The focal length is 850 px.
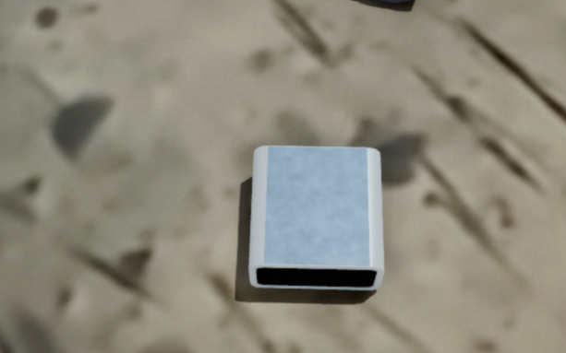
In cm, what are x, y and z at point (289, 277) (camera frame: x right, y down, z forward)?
(0.1, 2.3, 19.6)

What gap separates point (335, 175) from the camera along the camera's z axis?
192 millimetres

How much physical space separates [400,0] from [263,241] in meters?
0.085

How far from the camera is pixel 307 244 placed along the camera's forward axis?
0.607 feet

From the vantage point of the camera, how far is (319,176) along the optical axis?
19.2cm

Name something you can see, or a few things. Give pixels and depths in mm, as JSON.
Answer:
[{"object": "tube offcut", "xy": [316, 232], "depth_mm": 186}]

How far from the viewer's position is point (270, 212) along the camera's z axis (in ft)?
0.618

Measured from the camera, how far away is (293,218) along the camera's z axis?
0.188 meters

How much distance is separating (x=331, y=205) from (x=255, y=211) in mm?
17

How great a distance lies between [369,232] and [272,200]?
0.023 metres

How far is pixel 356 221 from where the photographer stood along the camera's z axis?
187 millimetres

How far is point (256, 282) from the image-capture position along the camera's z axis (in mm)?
193

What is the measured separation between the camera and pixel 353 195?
190 mm

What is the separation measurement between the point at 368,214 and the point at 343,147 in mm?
17

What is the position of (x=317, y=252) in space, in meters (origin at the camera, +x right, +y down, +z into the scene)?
(0.007, 0.017, 0.184)
